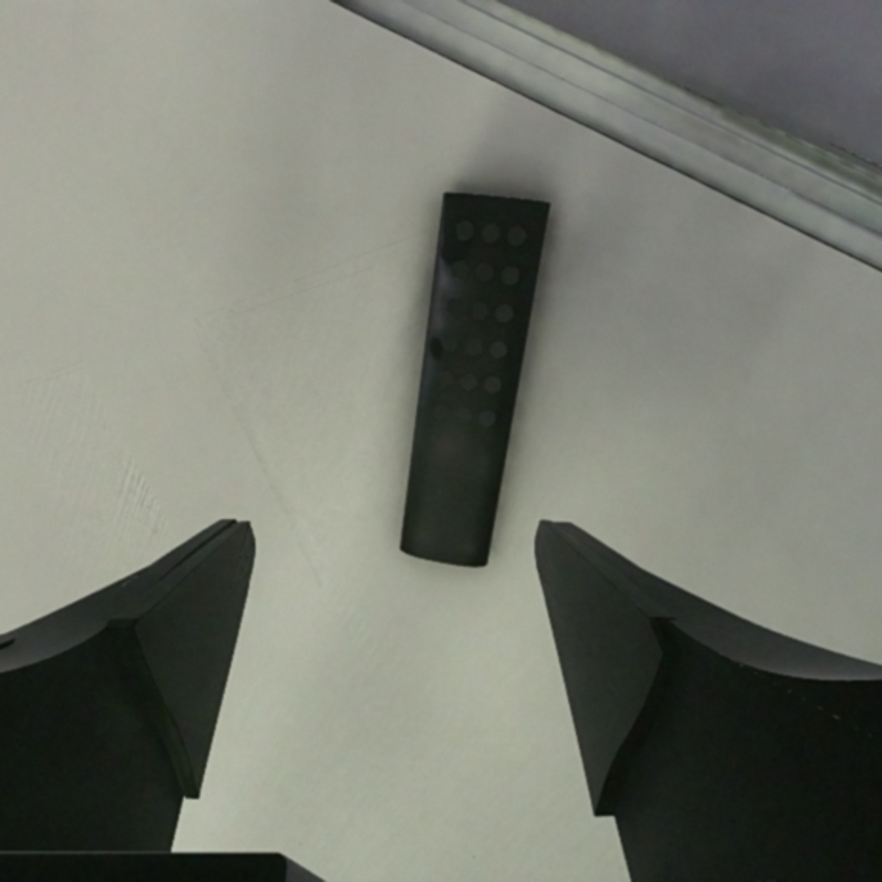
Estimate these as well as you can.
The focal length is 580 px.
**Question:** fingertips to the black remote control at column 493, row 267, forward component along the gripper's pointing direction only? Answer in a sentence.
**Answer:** Ignoring sideways offset, the black remote control is ahead of the fingertips along the gripper's axis by 11.0 cm.

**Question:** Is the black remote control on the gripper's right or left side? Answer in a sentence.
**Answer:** With respect to the fingers, the black remote control is located on the right.

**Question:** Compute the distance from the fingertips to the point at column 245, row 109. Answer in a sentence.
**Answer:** The point at column 245, row 109 sits 18.4 cm from the gripper's fingertips.

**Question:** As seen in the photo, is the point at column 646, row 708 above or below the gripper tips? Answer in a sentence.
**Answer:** The point at column 646, row 708 appears below the gripper tips in the photo.

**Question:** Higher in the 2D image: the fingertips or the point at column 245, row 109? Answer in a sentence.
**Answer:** The point at column 245, row 109 is higher in the 2D image.

